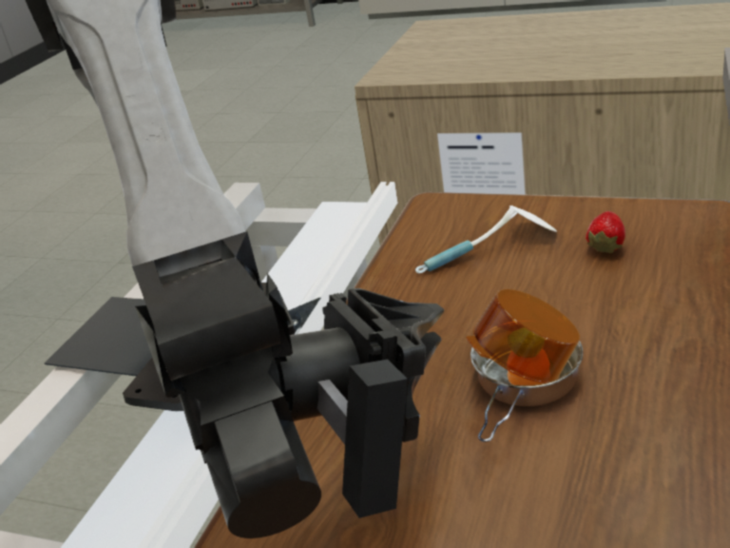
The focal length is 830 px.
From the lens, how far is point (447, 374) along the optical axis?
76.1cm

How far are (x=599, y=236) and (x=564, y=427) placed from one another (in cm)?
26.7

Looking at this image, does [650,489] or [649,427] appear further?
[649,427]

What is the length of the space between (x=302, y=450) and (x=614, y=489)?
0.854ft

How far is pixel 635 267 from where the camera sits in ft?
2.822

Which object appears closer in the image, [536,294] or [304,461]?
[304,461]

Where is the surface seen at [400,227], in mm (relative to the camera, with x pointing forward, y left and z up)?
(1011, -43, 56)

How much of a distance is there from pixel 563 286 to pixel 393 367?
0.414 m

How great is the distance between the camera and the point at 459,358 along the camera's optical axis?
778 millimetres

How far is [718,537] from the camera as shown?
0.568 meters

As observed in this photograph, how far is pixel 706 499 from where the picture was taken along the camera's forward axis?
59.6 centimetres

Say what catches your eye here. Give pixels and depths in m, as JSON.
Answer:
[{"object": "red toy strawberry", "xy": [600, 231], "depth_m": 0.871}, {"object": "silver pan", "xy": [489, 380], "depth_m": 0.702}, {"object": "white utensil", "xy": [459, 252], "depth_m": 0.914}, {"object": "orange transparent bowl", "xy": [549, 334], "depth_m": 0.682}]

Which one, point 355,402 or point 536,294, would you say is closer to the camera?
point 355,402

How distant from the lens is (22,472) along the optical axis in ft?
2.495

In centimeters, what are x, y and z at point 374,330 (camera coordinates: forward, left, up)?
(56.5, -0.7, -3.9)

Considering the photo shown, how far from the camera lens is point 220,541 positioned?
0.633m

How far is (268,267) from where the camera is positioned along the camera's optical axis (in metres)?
1.205

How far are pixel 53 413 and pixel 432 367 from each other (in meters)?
0.365
